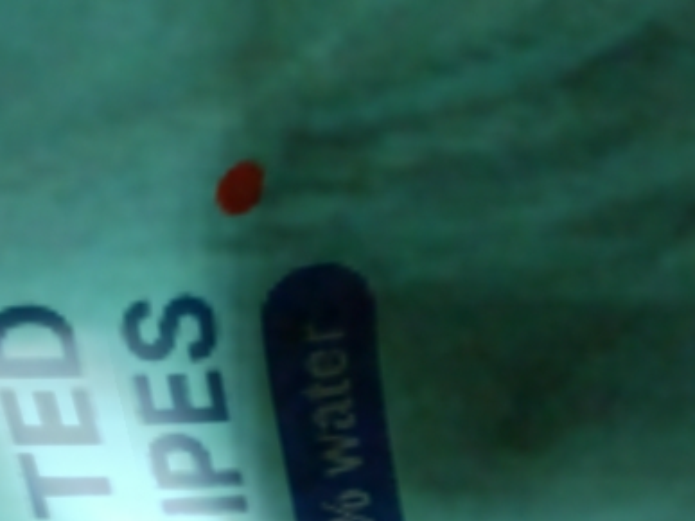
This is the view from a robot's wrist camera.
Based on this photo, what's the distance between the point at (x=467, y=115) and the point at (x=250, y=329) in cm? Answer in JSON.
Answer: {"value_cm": 1.3}
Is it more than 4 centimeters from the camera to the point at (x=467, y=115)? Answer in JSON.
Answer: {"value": true}
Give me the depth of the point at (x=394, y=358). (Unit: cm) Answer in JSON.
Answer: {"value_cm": 8.2}
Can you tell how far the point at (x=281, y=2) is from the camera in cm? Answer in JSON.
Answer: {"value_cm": 8.1}
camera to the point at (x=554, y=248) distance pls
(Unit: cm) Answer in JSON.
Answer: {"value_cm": 8.1}
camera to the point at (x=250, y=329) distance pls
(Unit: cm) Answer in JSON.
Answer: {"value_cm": 8.2}
